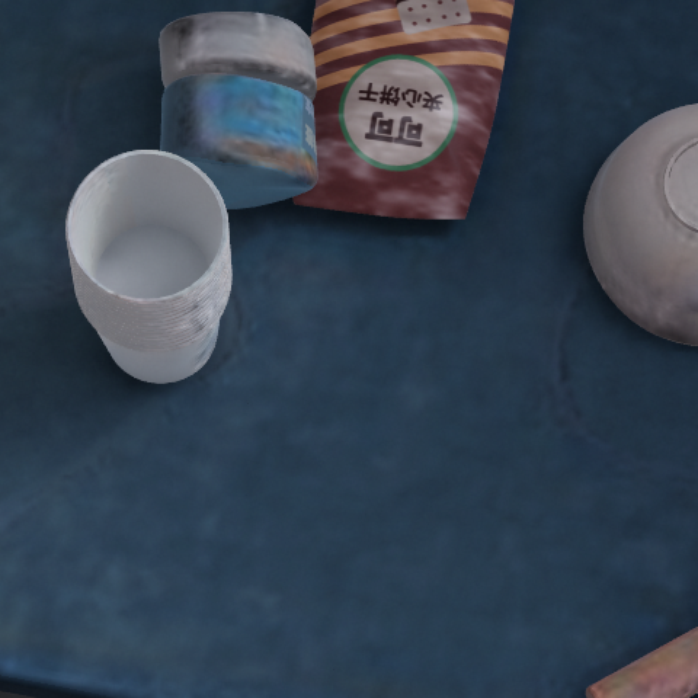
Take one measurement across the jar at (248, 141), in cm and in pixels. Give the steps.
Actual size ≈ 7.4 cm
Opposite edges: (161, 141), (315, 141)
Apparent size = 315 - 161 = 154 px
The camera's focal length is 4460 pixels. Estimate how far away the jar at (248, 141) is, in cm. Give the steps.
Distance from the camera = focal length × actual size / apparent size = 4460 × 7.4 / 154 = 214.3 cm
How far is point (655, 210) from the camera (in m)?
2.120
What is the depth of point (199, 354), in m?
2.134
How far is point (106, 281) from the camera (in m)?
2.104
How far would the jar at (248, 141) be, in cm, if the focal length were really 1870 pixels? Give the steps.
Distance from the camera = focal length × actual size / apparent size = 1870 × 7.4 / 154 = 89.9 cm
